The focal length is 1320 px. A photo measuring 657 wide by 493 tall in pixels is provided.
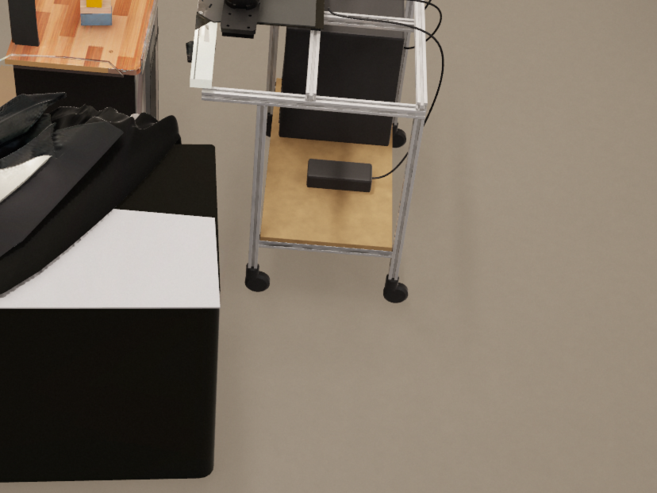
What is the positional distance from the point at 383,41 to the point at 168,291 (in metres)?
0.870

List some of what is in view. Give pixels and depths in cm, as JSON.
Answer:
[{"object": "black box", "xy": [38, 380], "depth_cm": 227.8}]

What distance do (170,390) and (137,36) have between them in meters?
0.721

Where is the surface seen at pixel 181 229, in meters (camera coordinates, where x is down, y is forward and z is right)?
(-0.029, 2.289, -0.254)

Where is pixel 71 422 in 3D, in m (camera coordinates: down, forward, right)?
(0.314, 2.366, -0.459)

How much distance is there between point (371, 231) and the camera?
109.76 inches

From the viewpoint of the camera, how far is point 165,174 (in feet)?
7.849

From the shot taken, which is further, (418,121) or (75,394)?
(418,121)

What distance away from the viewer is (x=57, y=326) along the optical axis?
2.185m

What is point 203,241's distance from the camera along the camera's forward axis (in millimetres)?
2273

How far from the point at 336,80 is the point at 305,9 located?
0.249 m

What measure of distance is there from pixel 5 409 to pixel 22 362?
13.2cm

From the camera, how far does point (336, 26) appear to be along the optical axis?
9.137ft

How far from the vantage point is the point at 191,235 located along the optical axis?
2.281 m

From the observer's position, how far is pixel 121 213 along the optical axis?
7.566 feet

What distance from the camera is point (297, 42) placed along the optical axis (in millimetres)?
2791

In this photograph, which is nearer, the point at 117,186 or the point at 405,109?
the point at 117,186

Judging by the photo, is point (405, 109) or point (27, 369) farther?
point (405, 109)
